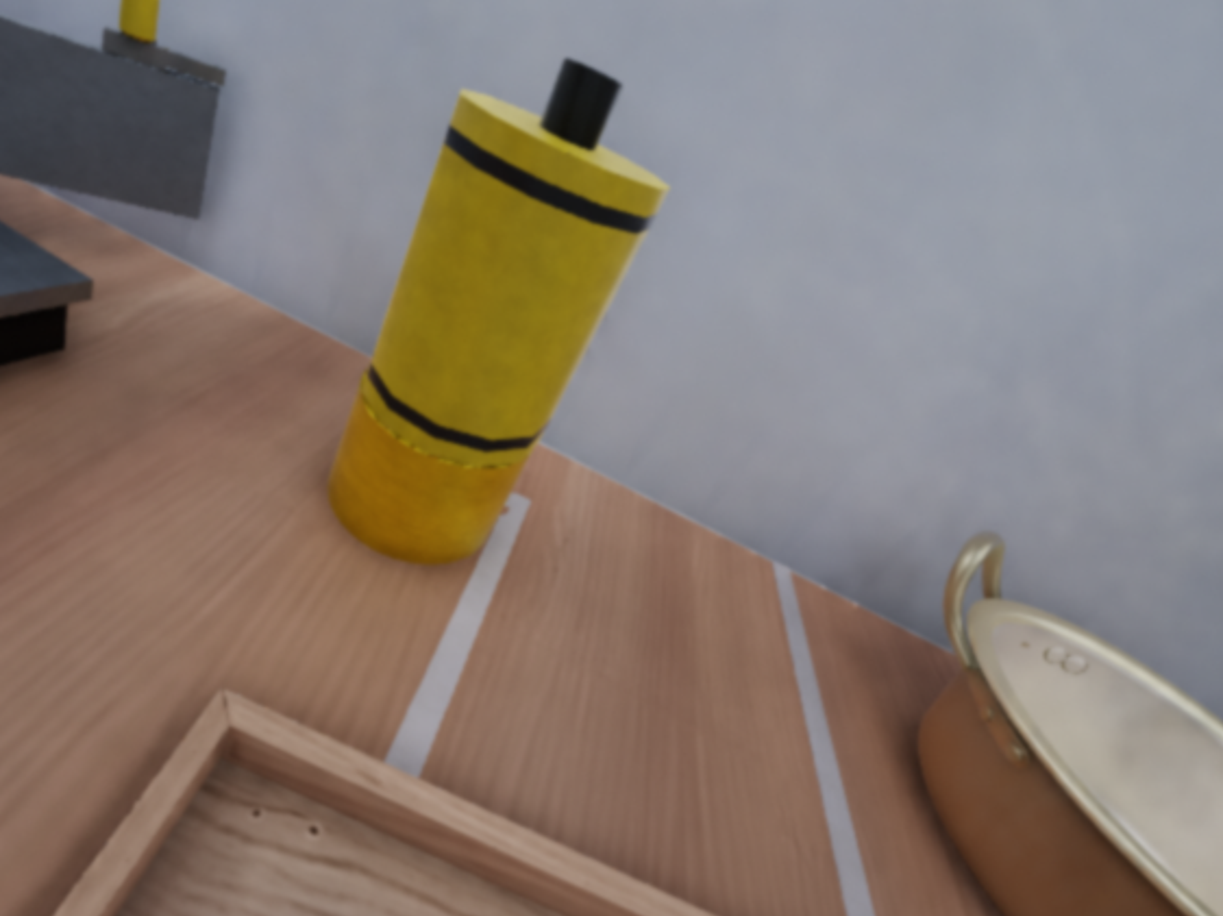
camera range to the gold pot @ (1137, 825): 28 cm.
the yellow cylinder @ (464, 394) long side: 14 cm.
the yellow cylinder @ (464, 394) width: 7 cm.
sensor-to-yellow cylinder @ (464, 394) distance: 21 cm.
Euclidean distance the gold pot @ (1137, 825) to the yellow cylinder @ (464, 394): 38 cm.
